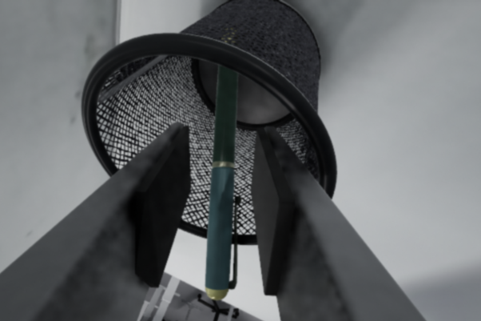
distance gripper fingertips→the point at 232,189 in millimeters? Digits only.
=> 20
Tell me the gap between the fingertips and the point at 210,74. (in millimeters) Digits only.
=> 90
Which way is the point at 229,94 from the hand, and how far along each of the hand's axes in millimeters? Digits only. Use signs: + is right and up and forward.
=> (+2, +22, +33)
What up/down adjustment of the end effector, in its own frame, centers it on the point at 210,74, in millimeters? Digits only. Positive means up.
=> +28
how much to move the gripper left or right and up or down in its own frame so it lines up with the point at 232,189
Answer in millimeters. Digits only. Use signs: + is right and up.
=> (+5, -18)
